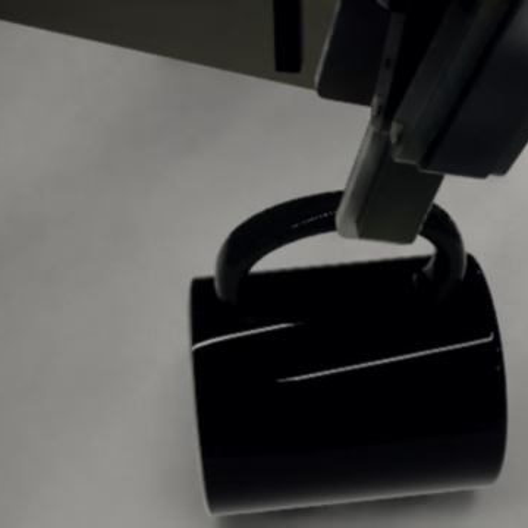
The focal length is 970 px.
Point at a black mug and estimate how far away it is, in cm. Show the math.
Pixel: (326, 370)
Opposite edges: (189, 362), (498, 330)
Size in pixels = √((498 - 189)² + (362 - 330)²) = 311 px
Real size ≈ 9.6 cm
Depth = focal length · real size / size in pixels = 970 · 9.6 / 311 = 29.9 cm
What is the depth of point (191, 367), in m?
0.295
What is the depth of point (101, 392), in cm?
38.9
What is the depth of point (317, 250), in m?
0.464
